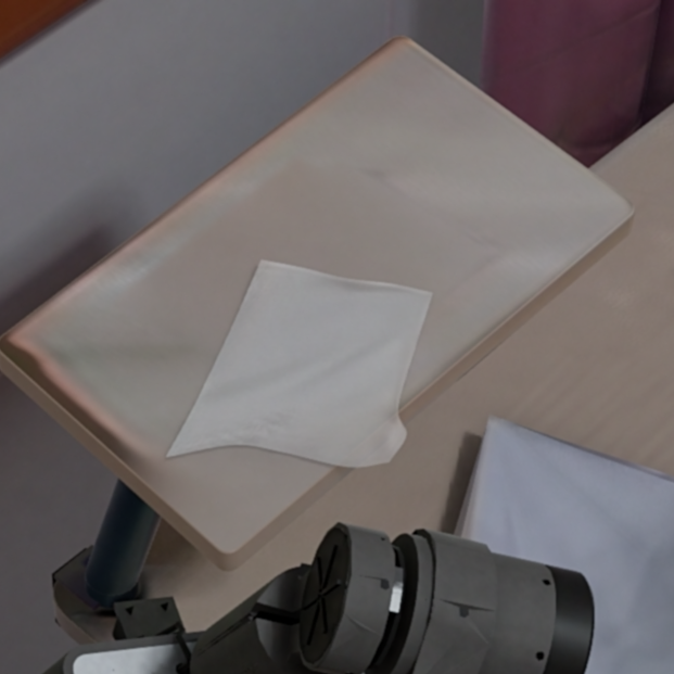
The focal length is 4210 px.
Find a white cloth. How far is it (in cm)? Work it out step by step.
Location: (283, 389)
Opposite edges: (217, 358), (401, 392)
Apparent size = sqrt((401 - 217)^2 + (392 - 358)^2) = 187 px
Physical size: about 9.4 cm
Distance from the camera = focal length * physical size / apparent size = 4210 * 9.4 / 187 = 211.6 cm
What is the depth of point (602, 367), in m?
2.372
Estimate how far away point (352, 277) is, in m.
2.119
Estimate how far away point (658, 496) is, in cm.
227.3
